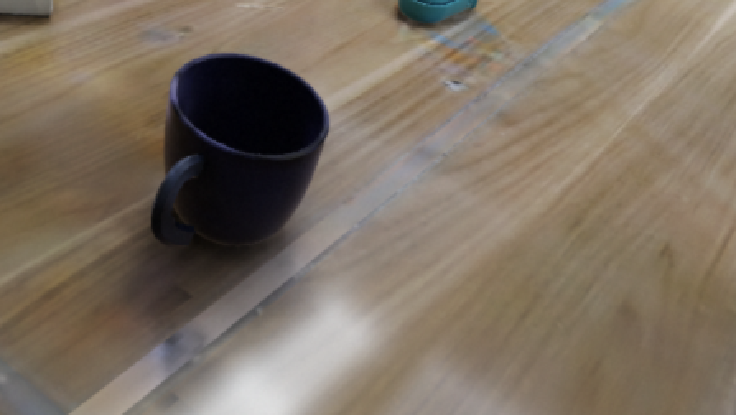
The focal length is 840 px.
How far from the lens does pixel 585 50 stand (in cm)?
79.0

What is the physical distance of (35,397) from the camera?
0.377 m

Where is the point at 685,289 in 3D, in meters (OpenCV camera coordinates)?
(0.210, 0.054, 0.552)

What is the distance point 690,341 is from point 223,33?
15.83 inches

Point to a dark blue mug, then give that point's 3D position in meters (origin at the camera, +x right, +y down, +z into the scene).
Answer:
(226,190), at (-0.072, -0.009, 0.428)

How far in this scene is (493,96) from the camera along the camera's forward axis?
0.681 metres

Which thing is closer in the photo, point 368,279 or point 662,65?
point 368,279

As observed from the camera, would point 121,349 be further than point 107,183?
No

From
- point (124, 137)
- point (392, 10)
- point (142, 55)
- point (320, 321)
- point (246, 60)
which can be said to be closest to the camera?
point (320, 321)

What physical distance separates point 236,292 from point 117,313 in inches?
2.47

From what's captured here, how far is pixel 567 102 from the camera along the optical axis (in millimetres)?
704

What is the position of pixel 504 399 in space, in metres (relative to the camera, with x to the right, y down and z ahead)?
(0.072, 0.101, 0.443)

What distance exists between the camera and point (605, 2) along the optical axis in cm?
89.1

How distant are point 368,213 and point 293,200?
0.289ft

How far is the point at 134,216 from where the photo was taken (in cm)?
47.8

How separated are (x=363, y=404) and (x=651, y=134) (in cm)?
40.2

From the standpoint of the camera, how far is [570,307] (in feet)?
1.676

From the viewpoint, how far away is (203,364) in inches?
16.23
